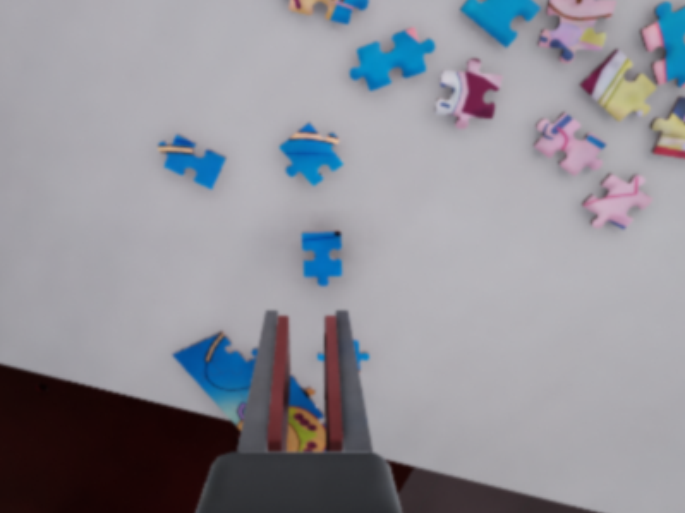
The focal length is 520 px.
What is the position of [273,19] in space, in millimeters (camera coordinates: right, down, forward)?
(-23, -79, 169)

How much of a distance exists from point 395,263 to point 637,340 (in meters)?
0.113

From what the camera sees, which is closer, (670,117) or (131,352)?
(670,117)

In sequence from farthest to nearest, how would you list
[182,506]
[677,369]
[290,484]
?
[182,506]
[677,369]
[290,484]

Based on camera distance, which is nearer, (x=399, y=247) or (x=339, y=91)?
(x=339, y=91)

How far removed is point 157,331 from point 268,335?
0.411ft

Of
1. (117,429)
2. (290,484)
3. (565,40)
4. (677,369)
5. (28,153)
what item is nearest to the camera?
(290,484)

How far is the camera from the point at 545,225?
20.7 cm

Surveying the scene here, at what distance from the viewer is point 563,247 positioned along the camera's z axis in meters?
0.212

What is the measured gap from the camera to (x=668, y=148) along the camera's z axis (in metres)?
0.188

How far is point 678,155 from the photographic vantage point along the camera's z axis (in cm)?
18.9

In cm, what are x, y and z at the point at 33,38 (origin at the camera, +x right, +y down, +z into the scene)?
(-10.8, -7.7, 17.3)

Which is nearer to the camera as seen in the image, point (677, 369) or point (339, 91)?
point (339, 91)

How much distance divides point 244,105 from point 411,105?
6.0cm

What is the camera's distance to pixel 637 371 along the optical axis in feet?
0.802

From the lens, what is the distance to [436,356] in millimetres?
243

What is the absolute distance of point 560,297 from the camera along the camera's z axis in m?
0.225

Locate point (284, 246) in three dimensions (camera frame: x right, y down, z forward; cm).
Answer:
(-2.4, -0.4, 21.5)

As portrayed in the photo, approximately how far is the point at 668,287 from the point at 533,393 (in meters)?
0.075

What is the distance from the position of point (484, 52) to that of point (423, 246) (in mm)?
77

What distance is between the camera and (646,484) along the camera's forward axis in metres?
0.285

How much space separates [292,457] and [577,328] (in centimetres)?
19.7

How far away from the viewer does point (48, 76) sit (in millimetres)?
180
